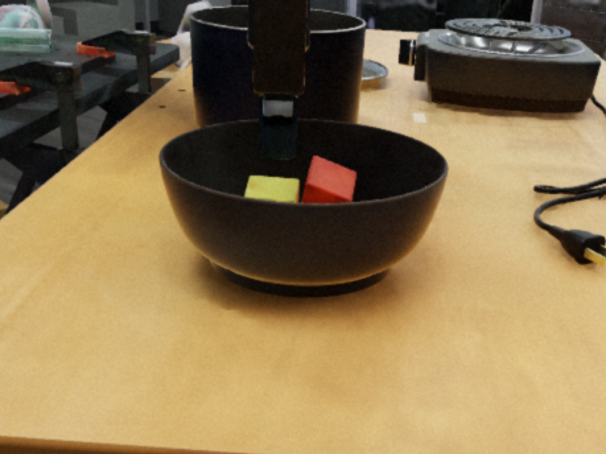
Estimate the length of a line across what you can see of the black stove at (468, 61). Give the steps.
Physical size ≈ 22.1 cm
Opposite edges: (399, 56), (598, 73)
Size in pixels = √((598 - 399)² + (73 - 56)²) = 200 px
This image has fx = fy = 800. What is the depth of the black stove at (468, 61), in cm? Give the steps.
Distance from the camera = focal length · physical size / size in pixels = 800 · 22.1 / 200 = 88.4 cm
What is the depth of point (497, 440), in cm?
34.6
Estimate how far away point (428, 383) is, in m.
0.384
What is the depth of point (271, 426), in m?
0.346
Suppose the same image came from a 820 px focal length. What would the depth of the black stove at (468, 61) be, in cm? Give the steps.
Distance from the camera = focal length · physical size / size in pixels = 820 · 22.1 / 200 = 90.6 cm
